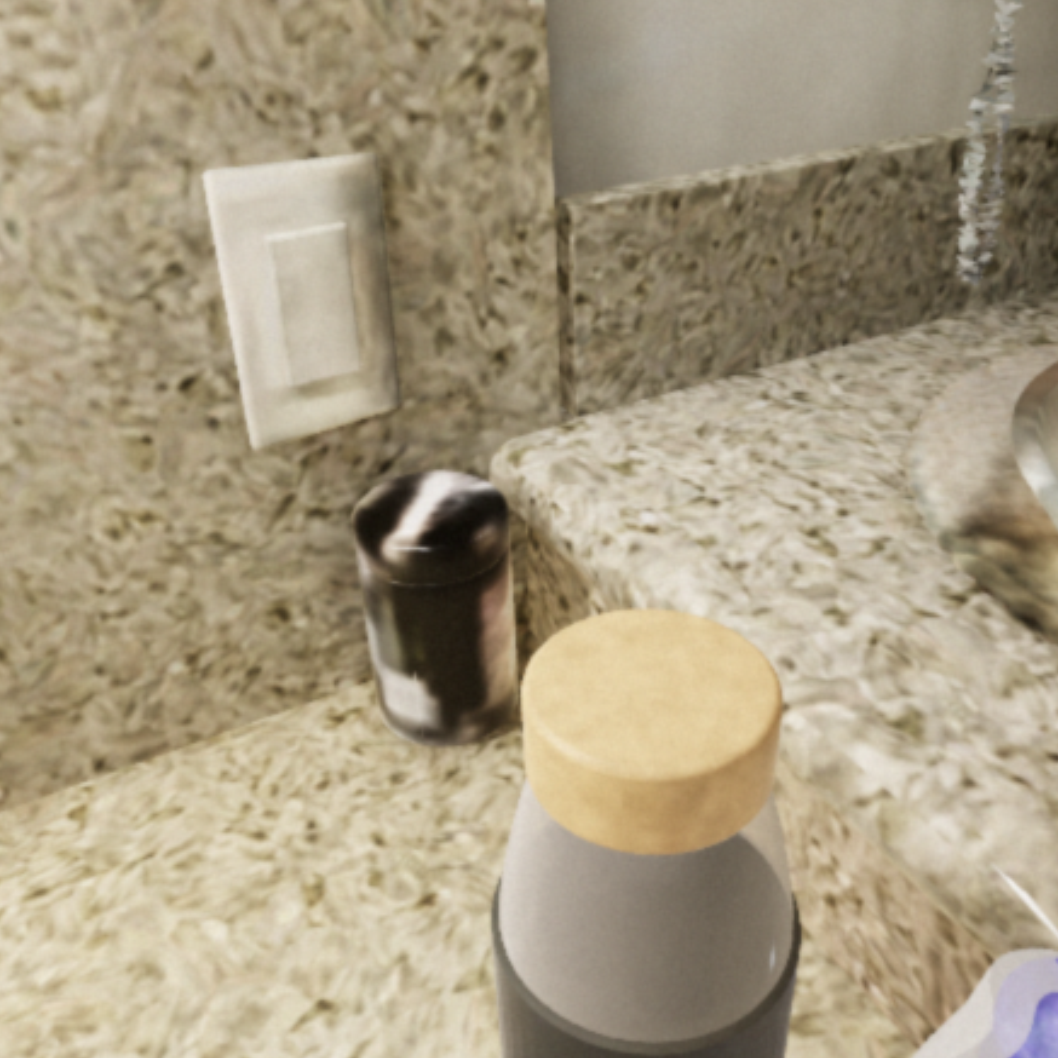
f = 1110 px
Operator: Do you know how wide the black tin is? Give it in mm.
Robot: Roughly 68 mm.
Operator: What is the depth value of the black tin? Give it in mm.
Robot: Roughly 486 mm.
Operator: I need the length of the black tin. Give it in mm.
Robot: Roughly 131 mm.
